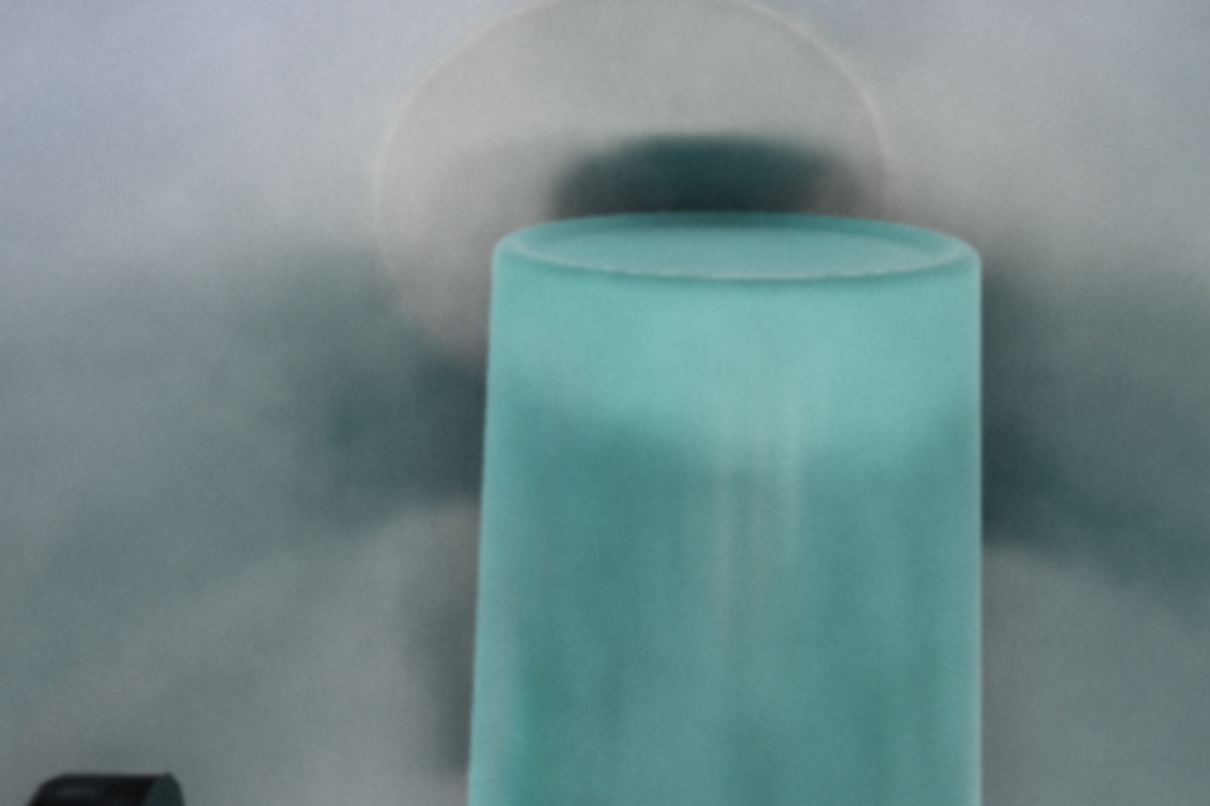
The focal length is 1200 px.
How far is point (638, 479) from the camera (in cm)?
8.1
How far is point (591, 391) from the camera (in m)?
0.081
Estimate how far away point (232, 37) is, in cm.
9.1
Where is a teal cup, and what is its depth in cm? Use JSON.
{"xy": [646, 669], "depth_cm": 8.3}
